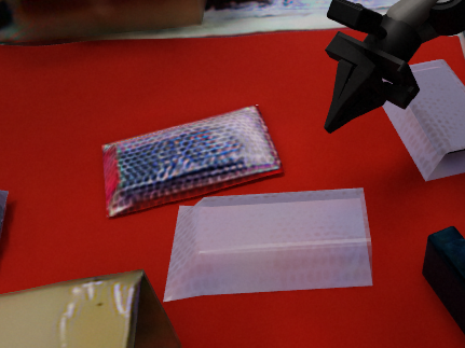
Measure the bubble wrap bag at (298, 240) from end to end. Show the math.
Actual size ≈ 23.5 cm
Endpoints: (171, 250), (369, 235)
Size in pixels = √((369 − 171)² + (250 − 235)²) = 199 px
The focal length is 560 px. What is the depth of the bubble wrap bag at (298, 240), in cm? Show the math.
Depth = focal length × actual size / size in pixels = 560 × 23.5 / 199 = 66.1 cm
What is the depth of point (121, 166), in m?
0.741
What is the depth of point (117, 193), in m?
0.720
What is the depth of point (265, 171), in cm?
75.3
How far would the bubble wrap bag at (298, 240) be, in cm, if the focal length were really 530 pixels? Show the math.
Depth = focal length × actual size / size in pixels = 530 × 23.5 / 199 = 62.6 cm
